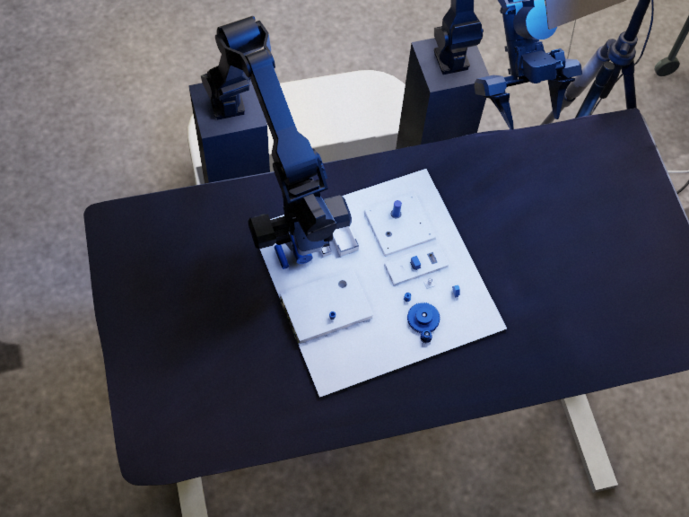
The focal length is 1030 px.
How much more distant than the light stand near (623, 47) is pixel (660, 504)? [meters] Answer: 0.64 m.
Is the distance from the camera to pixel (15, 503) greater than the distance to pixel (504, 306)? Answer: Yes.
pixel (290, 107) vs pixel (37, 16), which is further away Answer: Pixel (37, 16).
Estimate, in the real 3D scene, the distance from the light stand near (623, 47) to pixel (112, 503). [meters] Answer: 1.68 m.
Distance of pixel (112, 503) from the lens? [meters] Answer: 2.65 m.
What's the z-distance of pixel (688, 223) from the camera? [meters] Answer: 2.09 m.
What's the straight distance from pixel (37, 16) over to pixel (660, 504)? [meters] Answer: 2.43 m.
